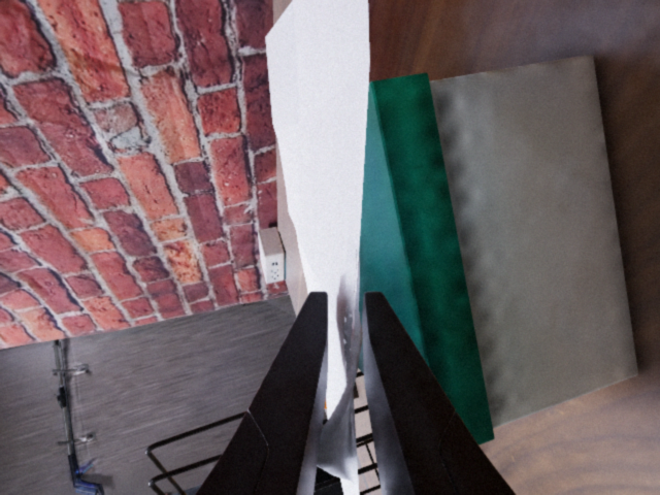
distance the black wire file holder at (182, 492) and the spot at pixel (443, 255)
0.352 metres
distance the spot at pixel (455, 317) and the spot at pixel (620, 91)
0.089 metres
distance the white rectangular sheet at (331, 94) and the white power outlet box at (265, 237)
0.886 metres
distance the spot at pixel (593, 363) and the spot at pixel (505, 279)
0.047 metres
distance the spot at pixel (240, 99) and the spot at pixel (301, 295)
0.400 metres
Depth reading at the white power outlet box at (265, 237)?
0.999 metres
Relative to the camera, is the black wire file holder at (182, 492) farther off than the white rectangular sheet at (331, 94)?
Yes
From the camera, how far is the spot at pixel (301, 295)?
0.917 metres
